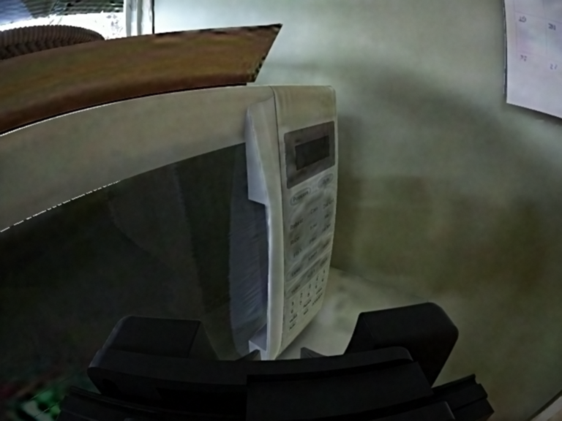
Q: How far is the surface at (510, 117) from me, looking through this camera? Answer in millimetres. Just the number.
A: 227
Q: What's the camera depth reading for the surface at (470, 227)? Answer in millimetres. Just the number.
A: 306
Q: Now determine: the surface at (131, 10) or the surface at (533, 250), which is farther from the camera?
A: surface at (131, 10)
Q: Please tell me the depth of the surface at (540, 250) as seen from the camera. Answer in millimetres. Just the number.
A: 248
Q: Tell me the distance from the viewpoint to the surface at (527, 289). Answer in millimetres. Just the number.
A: 272
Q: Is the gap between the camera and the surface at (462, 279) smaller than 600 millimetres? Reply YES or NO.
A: YES
